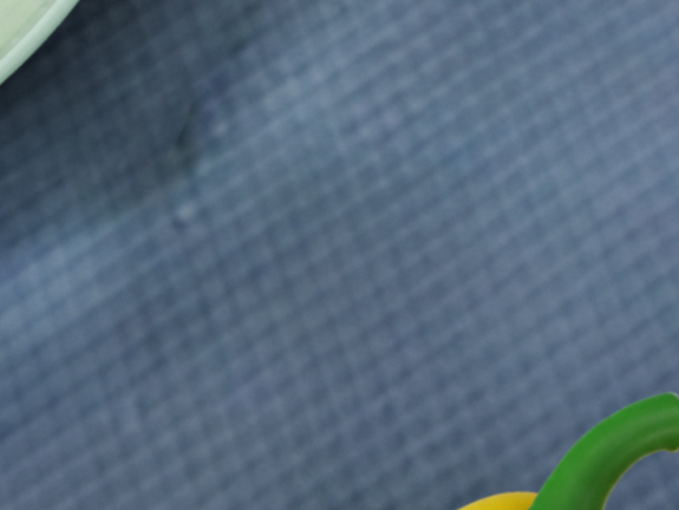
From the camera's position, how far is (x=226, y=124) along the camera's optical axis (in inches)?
8.96

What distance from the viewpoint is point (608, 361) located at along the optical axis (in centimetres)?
20.5

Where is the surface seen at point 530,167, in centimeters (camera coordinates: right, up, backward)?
(3.7, 1.7, -21.6)

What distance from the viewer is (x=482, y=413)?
20.6 centimetres

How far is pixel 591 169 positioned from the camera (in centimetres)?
21.4

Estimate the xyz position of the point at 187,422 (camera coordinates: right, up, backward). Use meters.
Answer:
(-0.028, -0.031, -0.215)

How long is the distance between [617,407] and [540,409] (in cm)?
1.4

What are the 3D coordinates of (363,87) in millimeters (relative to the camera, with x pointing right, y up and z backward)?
(5, 32, -225)

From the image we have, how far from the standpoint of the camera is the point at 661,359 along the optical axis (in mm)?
203

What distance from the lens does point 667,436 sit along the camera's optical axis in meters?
0.134

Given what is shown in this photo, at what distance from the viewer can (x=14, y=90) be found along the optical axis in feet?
0.775

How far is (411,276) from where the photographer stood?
0.215 metres

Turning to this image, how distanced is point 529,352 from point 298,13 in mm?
82

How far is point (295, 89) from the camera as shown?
0.745 ft
